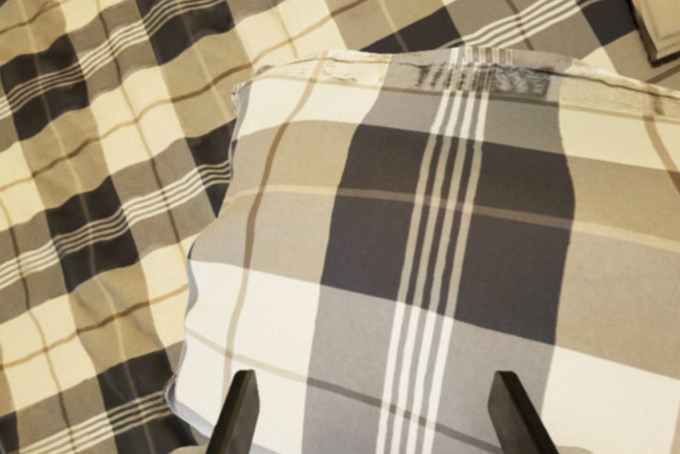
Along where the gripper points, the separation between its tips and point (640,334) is 5.9 centimeters.
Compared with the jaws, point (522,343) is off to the right.
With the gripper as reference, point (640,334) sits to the right.
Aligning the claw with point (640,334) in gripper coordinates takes 16.4 centimeters to the right and 3.7 centimeters down.
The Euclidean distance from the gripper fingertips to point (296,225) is 16.5 centimeters.
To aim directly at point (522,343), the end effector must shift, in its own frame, down.
